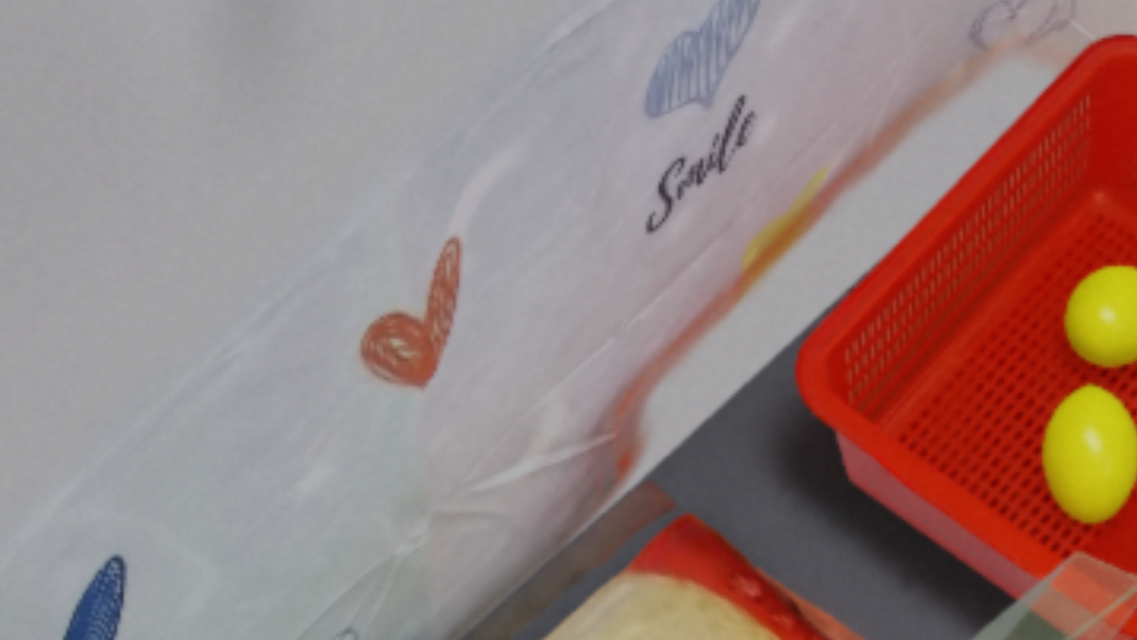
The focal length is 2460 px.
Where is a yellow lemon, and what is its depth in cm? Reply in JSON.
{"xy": [1113, 302], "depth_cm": 139.5}
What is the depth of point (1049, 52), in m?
1.505
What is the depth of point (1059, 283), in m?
1.462
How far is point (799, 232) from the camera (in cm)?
140.1
